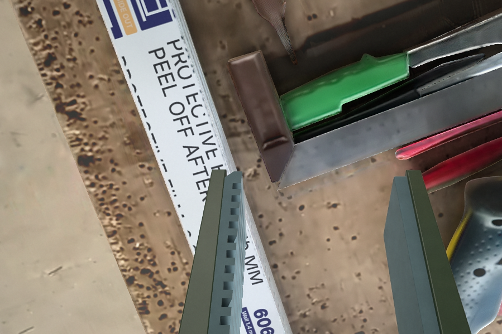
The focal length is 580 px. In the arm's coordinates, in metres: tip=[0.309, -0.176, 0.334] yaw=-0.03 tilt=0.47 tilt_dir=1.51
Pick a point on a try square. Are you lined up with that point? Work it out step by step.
Try square: at (259, 83)
Spot straight below the gripper: (289, 64)
Offset right in the picture: about -0.023 m
Offset up in the picture: about -0.011 m
Picture right, in the arm's axes = (cos(yaw), sin(yaw)) = (cos(-0.03), sin(-0.03)) = (1.000, -0.030)
Picture up, in the arm's axes = (-sin(yaw), cos(yaw)) = (0.030, 1.000)
Move = offset right * picture right + offset up * picture up = -0.023 * (1.000, -0.030) + (-0.011) * (0.030, 1.000) = (-0.023, -0.010) m
Goal = tip + move = (0.309, -0.176) + (-0.023, -0.010) = (0.286, -0.186) m
Length of the move = sqrt((-0.023)^2 + (-0.010)^2) = 0.025 m
Lined up (within 0.02 m)? 0.025 >= 0.02, so no
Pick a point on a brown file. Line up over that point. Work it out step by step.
Brown file: at (271, 7)
Spot straight below the gripper: (289, 64)
Offset right in the picture: about -0.014 m
Offset up in the picture: about 0.043 m
Picture right, in the arm's axes = (cos(yaw), sin(yaw)) = (cos(-0.03), sin(-0.03)) = (1.000, -0.030)
Picture up, in the arm's axes = (-sin(yaw), cos(yaw)) = (0.030, 1.000)
Move = offset right * picture right + offset up * picture up = -0.014 * (1.000, -0.030) + 0.043 * (0.030, 1.000) = (-0.013, 0.043) m
Goal = tip + move = (0.309, -0.176) + (-0.013, 0.043) = (0.296, -0.133) m
Length of the move = sqrt((-0.013)^2 + 0.043^2) = 0.045 m
Already lined up (within 0.02 m)? 0.045 >= 0.02, so no
